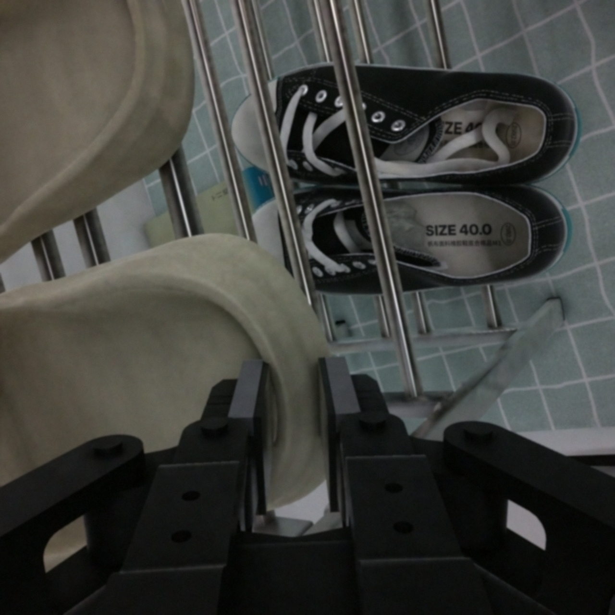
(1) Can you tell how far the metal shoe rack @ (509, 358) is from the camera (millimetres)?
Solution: Approx. 406 millimetres.
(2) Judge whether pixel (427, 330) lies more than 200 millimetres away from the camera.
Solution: Yes.
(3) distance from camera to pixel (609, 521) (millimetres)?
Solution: Approx. 85 millimetres.
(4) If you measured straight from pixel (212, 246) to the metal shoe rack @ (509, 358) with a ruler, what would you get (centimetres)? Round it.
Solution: Approx. 29 centimetres.
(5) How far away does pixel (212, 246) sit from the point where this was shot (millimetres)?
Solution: Approx. 168 millimetres.
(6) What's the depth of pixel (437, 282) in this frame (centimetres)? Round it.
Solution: Approx. 44 centimetres.
